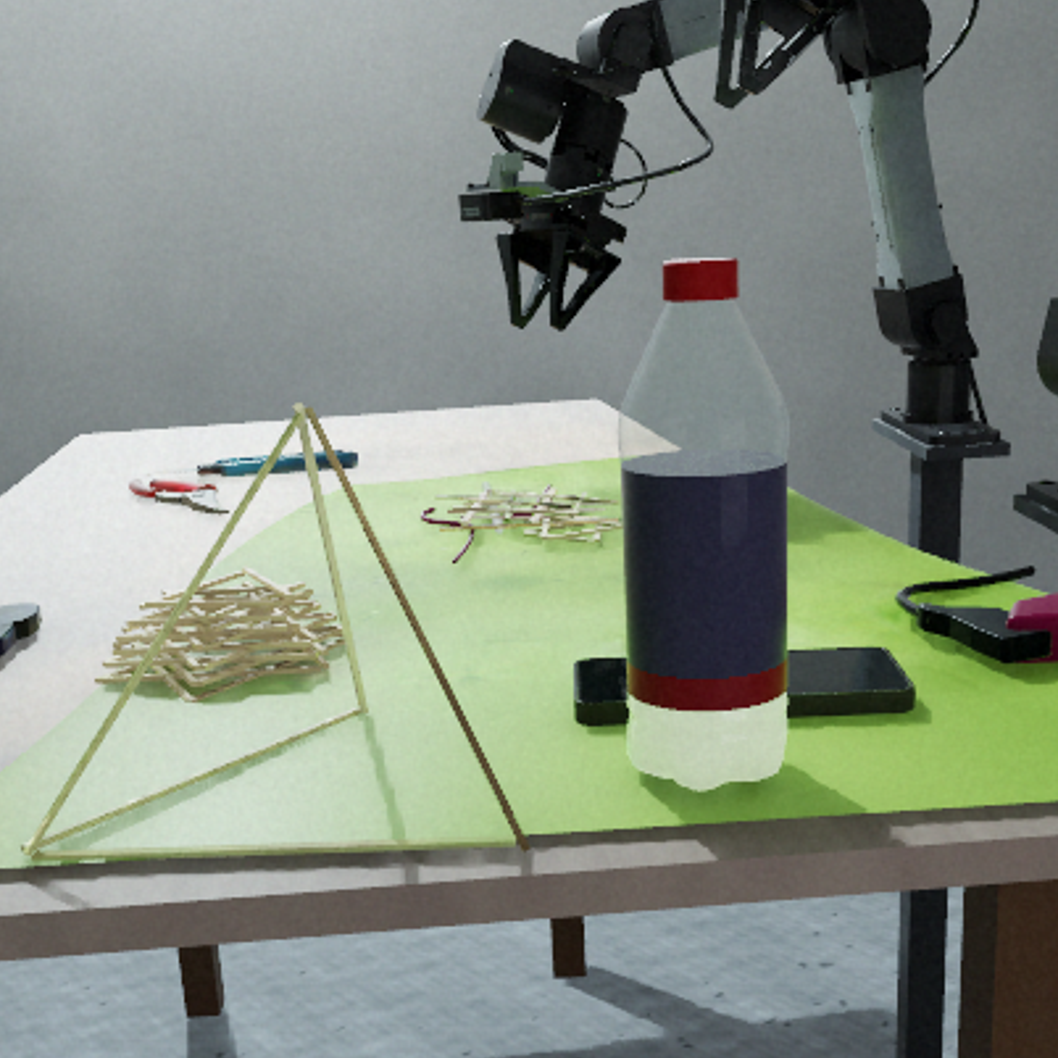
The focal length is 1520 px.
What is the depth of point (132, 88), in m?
2.524
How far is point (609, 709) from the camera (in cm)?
72.3
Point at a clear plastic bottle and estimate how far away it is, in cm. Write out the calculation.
Position in the image: (735, 514)
Edge pixels: (704, 300), (704, 789)
Size in pixels = 789 - 300 = 489 px
Physical size ≈ 19.6 cm
Distance from the camera = focal length · physical size / size in pixels = 1520 · 19.6 / 489 = 60.9 cm
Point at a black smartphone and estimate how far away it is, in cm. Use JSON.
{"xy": [827, 696], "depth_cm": 72.0}
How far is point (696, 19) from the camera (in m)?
1.334
